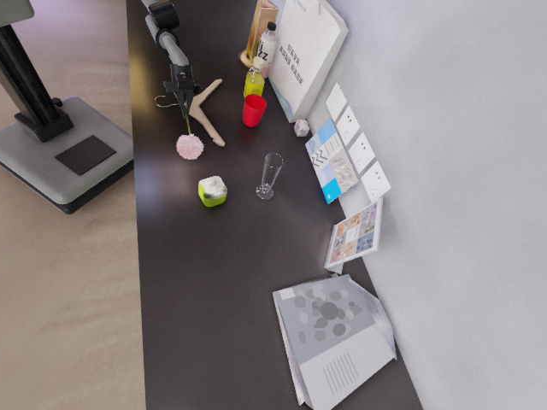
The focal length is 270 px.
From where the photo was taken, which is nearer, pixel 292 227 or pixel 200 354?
pixel 200 354

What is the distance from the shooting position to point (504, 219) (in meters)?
0.439

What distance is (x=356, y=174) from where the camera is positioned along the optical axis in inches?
31.43

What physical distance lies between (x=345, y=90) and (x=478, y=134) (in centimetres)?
43.0

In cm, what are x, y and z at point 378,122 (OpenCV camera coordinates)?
(27.6, -21.6, 69.2)

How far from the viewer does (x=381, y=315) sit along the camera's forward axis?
729 mm

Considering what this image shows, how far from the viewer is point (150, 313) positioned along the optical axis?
24.25 inches

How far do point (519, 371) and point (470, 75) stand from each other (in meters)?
0.527

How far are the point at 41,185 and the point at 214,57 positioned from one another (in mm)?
939

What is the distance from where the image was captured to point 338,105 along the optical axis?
0.839m

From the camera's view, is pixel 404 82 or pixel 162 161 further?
pixel 162 161

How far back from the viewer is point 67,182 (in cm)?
126.5

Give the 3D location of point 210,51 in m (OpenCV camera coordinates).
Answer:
(-0.246, -0.610, 1.091)

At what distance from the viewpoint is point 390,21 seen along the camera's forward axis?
62.0 cm

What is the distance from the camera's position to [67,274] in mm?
1270

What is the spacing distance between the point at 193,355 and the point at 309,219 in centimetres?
46.7

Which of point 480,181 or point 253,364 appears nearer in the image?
point 480,181

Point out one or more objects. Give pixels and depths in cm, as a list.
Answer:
- blue patterned panel [332, 169]: 86.8 cm
- pink flower [189, 146]: 75.1 cm
- grey magazine [354, 341]: 67.4 cm
- red cup [251, 118]: 90.7 cm
- menu stand [364, 232]: 66.5 cm
- white paper bag [297, 73]: 92.3 cm
